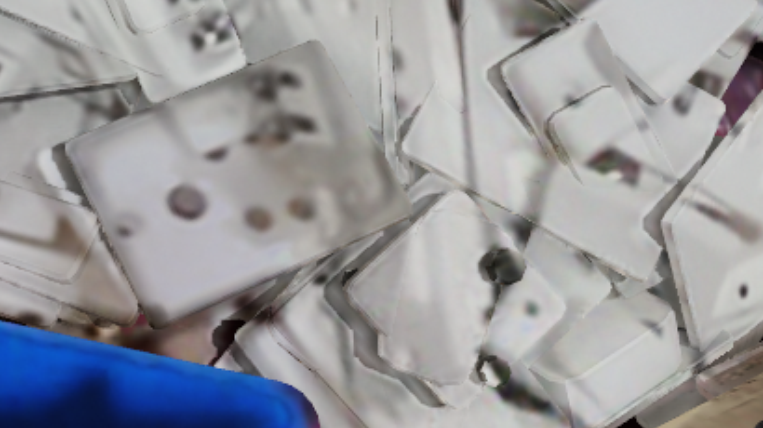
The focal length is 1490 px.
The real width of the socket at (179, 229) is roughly 0.057 metres.
